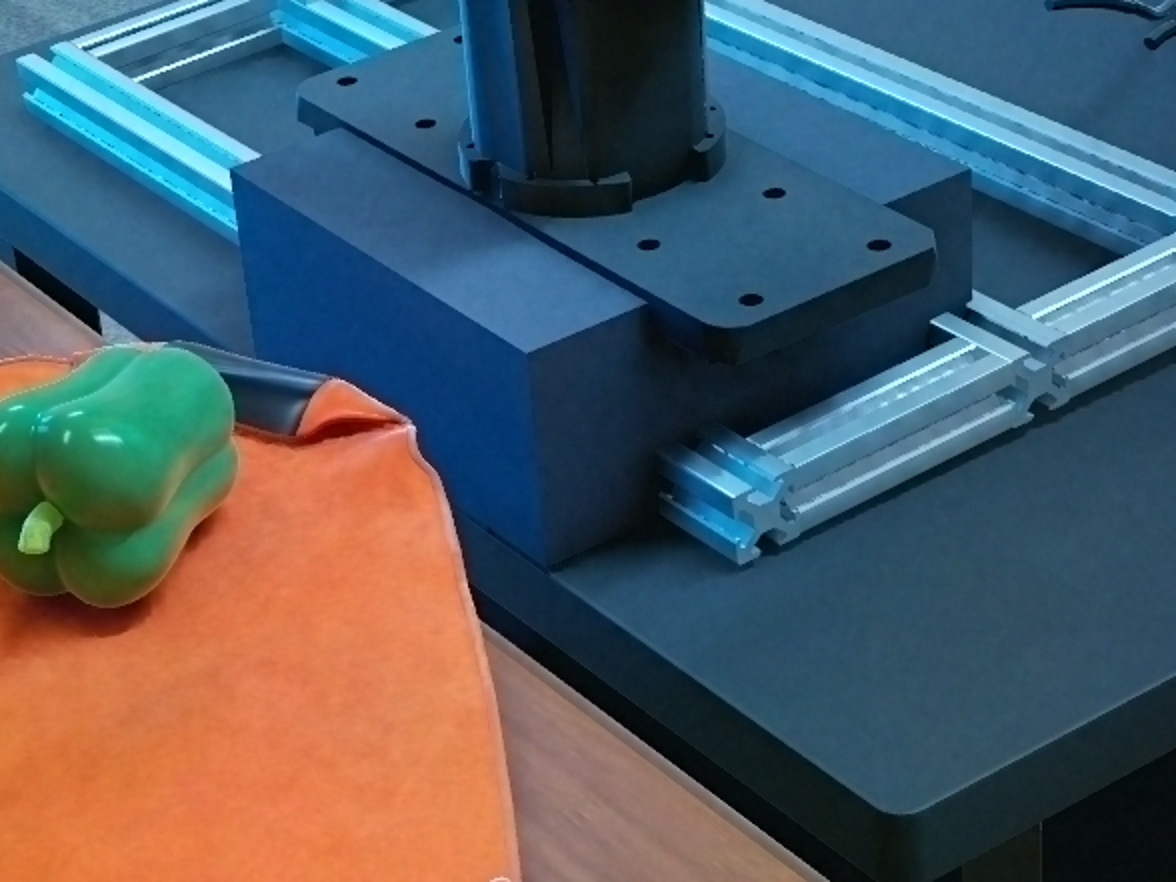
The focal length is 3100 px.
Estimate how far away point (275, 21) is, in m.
1.066
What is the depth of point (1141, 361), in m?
0.814
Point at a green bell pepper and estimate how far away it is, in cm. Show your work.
Location: (77, 503)
Edges: (60, 380), (159, 581)
Size in the image = √((159 - 60)² + (581 - 380)²) = 224 px
Physical size ≈ 4.8 cm
Distance = focal length × physical size / size in the image = 3100 × 4.8 / 224 = 66.4 cm
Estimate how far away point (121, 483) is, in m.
0.618
